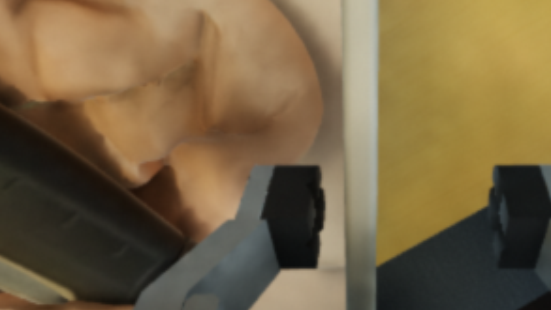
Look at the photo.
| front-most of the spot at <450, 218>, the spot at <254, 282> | The spot at <254, 282> |
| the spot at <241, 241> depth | 9.6 centimetres |
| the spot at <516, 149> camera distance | 24.6 centimetres |
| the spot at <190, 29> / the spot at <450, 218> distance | 17.6 centimetres |
